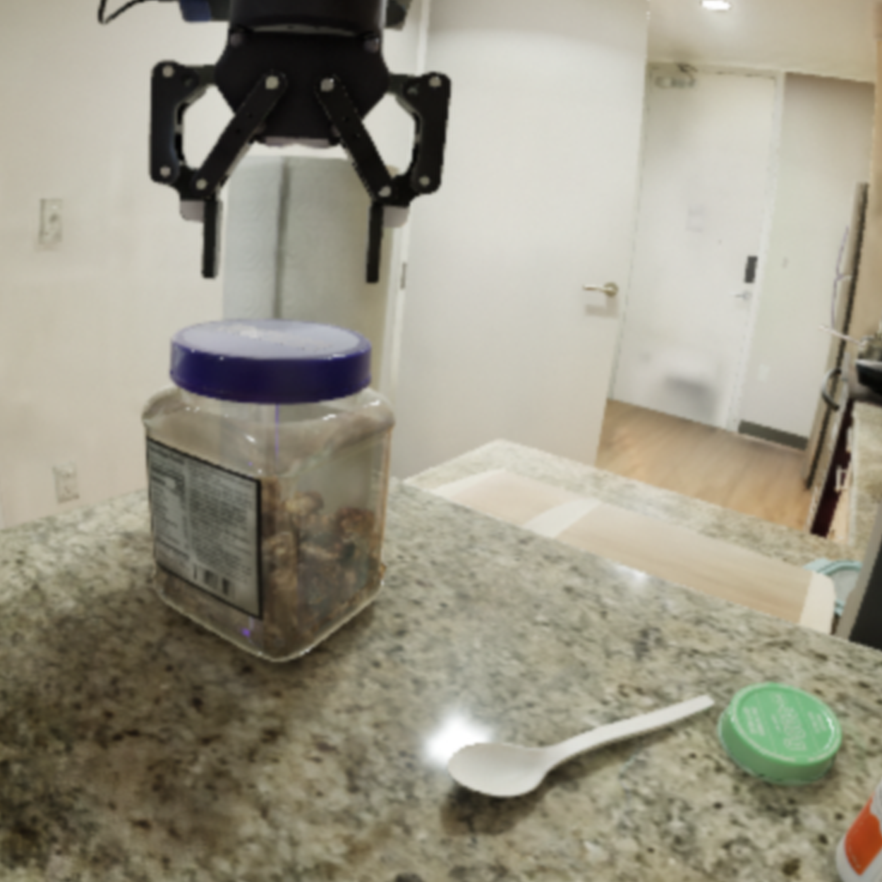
Looking at the clear container at pixel (219, 509), how wide is it? Report lengths in centimetres.
=> approximately 14.1 centimetres
I need the actual distance from the knife block at pixel (876, 617) to the clear container at pixel (219, 509), not the on-screen one. Report lengths in centimetres.
=> approximately 49.9 centimetres
How far is the knife block at pixel (876, 617) from me, looking through this camera? Report lengths in centimetres.
=> approximately 42.4 centimetres
